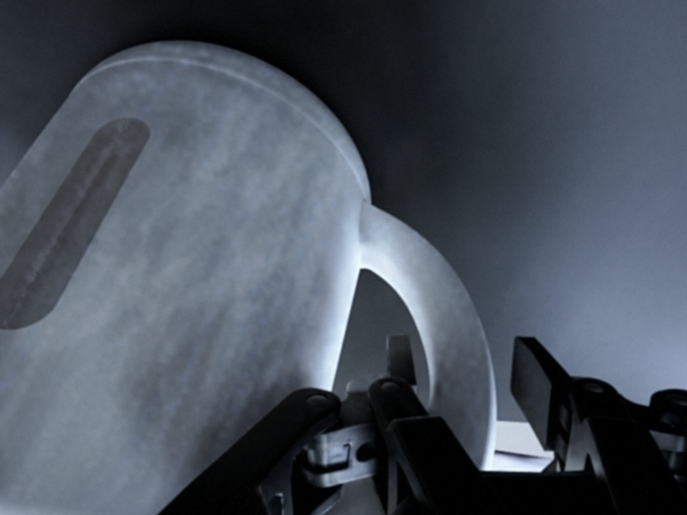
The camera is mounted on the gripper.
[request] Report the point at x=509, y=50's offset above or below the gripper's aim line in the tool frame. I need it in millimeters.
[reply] up 102
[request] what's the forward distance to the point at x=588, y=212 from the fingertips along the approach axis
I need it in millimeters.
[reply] 58
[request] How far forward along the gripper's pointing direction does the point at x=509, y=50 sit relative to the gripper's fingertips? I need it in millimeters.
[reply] 21
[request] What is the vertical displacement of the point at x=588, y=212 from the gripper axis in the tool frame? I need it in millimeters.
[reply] up 44
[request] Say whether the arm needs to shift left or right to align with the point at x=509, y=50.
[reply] right
